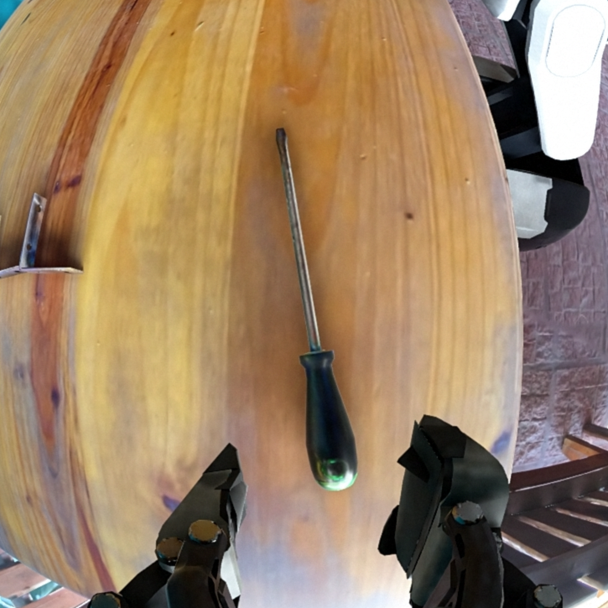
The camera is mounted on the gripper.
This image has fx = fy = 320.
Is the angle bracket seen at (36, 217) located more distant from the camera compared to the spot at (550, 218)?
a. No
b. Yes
a. No
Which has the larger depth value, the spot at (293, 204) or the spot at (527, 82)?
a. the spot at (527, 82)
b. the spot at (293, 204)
a. the spot at (527, 82)
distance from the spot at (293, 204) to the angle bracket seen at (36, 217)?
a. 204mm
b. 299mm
a. 204mm
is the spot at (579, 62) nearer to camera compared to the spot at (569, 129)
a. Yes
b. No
a. Yes
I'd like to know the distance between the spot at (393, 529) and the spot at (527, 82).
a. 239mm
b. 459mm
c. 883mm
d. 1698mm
c. 883mm
